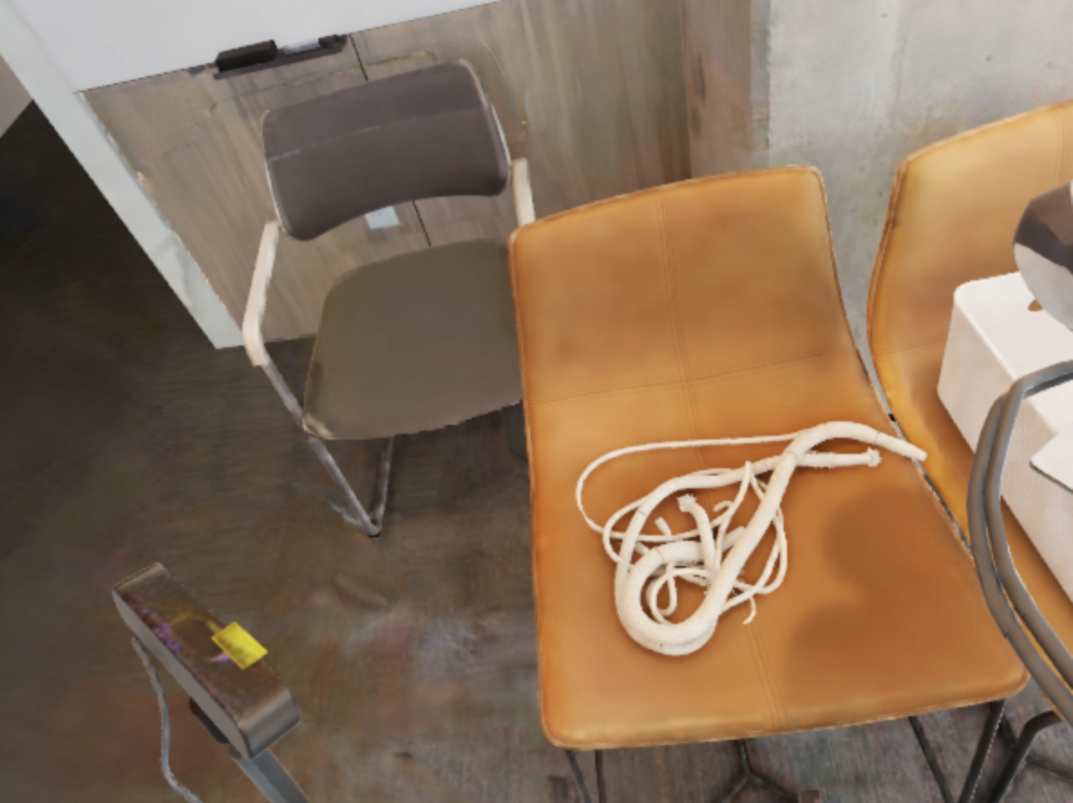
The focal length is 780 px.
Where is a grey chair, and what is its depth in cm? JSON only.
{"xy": [447, 353], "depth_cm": 152.7}
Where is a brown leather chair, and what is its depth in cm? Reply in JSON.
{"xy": [862, 623], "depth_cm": 78.7}
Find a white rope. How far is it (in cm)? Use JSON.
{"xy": [697, 483], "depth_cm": 92.5}
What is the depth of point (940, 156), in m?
0.83
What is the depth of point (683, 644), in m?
0.80
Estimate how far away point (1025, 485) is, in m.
0.77
